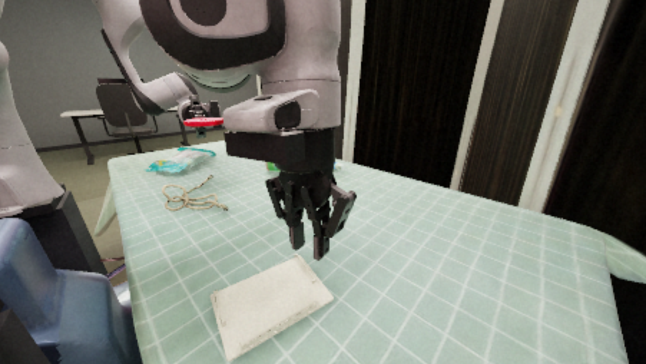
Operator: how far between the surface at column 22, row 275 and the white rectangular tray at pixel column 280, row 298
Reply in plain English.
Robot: The surface at column 22, row 275 and the white rectangular tray at pixel column 280, row 298 sit about 47.7 centimetres from each other.
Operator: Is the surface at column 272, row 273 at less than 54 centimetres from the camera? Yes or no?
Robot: Yes
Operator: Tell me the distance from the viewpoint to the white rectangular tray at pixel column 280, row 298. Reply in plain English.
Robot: The white rectangular tray at pixel column 280, row 298 sits 30.5 centimetres from the camera.
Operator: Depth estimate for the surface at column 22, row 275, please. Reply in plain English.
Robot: The range from the camera to the surface at column 22, row 275 is 36.8 centimetres.
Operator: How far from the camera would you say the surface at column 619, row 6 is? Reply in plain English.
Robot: The surface at column 619, row 6 appears at a camera distance of 42.1 centimetres.
